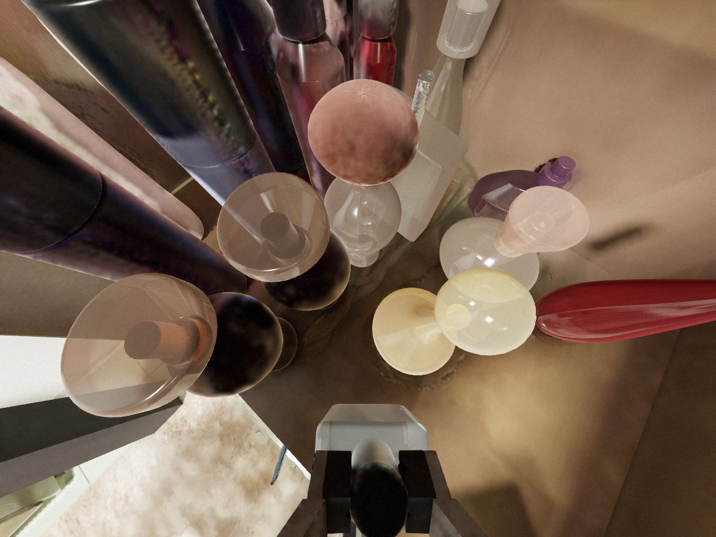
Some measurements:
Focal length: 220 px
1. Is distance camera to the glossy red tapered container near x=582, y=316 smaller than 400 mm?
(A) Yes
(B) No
A
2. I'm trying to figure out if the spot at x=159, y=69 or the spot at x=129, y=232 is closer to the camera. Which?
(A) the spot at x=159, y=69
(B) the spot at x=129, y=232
A
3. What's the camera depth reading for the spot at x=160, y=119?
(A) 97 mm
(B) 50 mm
A
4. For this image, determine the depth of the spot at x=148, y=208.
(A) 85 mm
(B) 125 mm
B
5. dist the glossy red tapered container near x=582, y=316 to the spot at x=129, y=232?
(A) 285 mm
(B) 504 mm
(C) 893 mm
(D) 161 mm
A
